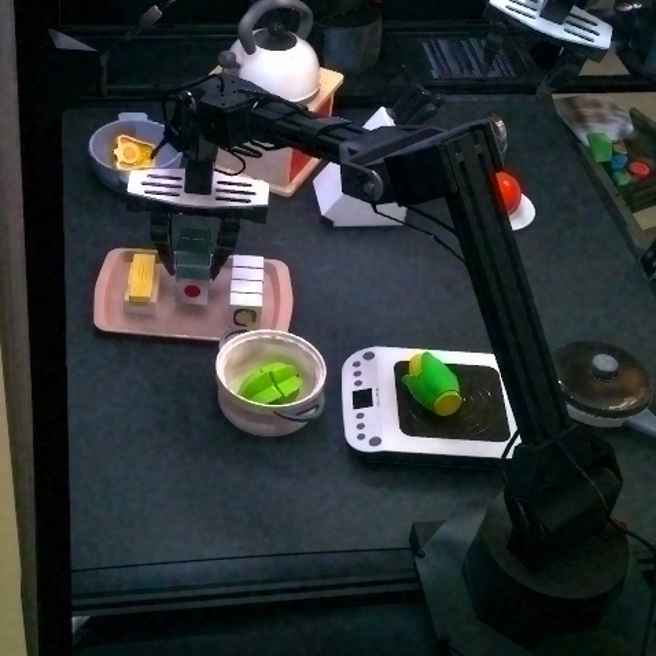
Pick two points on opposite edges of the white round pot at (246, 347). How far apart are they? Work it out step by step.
Physical size ≈ 11.0 cm
Edge pixels: (215, 379), (323, 385)
Size in the image = √((323 − 215)² + (385 − 379)²) = 108 px
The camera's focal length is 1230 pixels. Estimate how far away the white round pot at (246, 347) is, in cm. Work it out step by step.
Depth = focal length × physical size ÷ size in the image = 1230 × 11.0 ÷ 108 = 125.3 cm
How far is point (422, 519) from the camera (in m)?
1.202
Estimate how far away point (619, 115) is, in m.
1.978
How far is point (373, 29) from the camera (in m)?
1.712
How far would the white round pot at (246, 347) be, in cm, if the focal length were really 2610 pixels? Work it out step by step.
Depth = focal length × physical size ÷ size in the image = 2610 × 11.0 ÷ 108 = 265.8 cm
